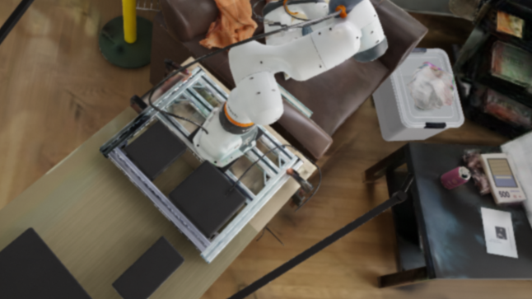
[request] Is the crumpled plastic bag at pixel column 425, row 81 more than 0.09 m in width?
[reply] Yes
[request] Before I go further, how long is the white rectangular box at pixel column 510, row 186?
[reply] 0.21 m end to end.
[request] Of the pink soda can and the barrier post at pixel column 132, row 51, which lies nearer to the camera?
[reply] The pink soda can is closer.
